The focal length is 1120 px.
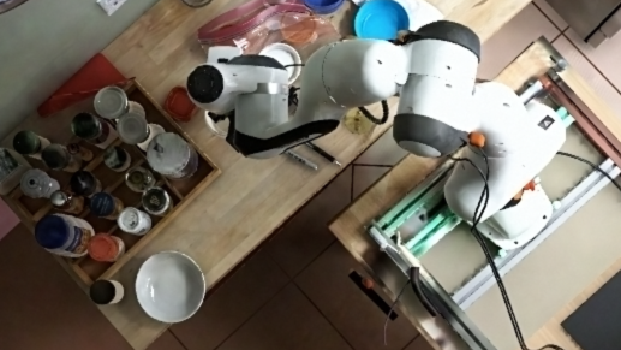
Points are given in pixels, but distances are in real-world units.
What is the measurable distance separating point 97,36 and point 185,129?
265 mm

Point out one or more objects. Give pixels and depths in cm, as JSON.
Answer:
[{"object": "jar", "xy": [101, 294], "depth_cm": 224.3}, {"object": "white bowl", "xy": [174, 282], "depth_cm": 233.9}, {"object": "red curved sheet", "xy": [70, 96], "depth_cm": 226.1}]

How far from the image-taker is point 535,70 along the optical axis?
7.920ft

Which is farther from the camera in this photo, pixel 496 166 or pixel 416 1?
pixel 416 1

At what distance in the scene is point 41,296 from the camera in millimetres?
3255

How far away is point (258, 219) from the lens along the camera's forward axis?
2.353m

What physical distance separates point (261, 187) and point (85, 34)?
478 millimetres

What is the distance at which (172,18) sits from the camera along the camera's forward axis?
2.400 meters

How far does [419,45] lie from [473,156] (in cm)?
24.5

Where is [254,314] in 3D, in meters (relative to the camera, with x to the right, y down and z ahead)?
(-0.162, 0.401, 3.230)

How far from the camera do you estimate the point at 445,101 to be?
1695mm

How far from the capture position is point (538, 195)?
2.277 m

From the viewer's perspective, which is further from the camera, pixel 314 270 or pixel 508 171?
pixel 314 270

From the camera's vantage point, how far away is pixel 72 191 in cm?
236.3

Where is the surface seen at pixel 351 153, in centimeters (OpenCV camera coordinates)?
(8.6, -4.6, 236.0)

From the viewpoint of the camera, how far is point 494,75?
327.4cm

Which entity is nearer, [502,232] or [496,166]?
[496,166]

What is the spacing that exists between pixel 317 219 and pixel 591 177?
3.532ft
